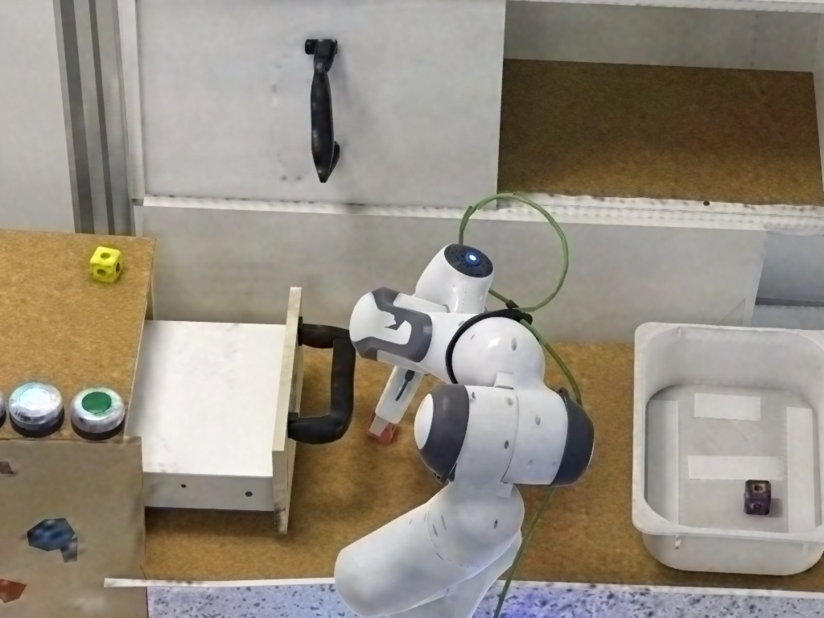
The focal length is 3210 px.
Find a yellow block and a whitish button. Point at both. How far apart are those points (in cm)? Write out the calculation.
Yellow block: pixel (102, 270), depth ≈ 441.1 cm
Whitish button: pixel (24, 413), depth ≈ 417.3 cm
Gap in the image plane ≈ 20.4 cm
Depth gap = 441.1 − 417.3 = 23.8 cm
Distance = √(gap in the image plane² + depth gap²) = √(20.4² + 23.8²) = 31.3 cm
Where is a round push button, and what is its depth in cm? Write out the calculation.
Pixel: (82, 426)
Edges: (70, 413), (125, 413)
Span in pixels = 125 − 70 = 55 px
Real span ≈ 7.1 cm
Distance = focal length × real span ÷ span in pixels = 3210 × 7.1 ÷ 55 = 414.4 cm
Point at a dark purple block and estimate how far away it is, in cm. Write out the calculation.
Pixel: (757, 498)
Edges: (757, 480), (757, 514)
Span in pixels = 514 − 480 = 34 px
Real span ≈ 4.7 cm
Distance = focal length × real span ÷ span in pixels = 3210 × 4.7 ÷ 34 = 443.7 cm
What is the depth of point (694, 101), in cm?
471.4
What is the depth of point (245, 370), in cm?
445.6
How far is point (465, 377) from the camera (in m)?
3.93
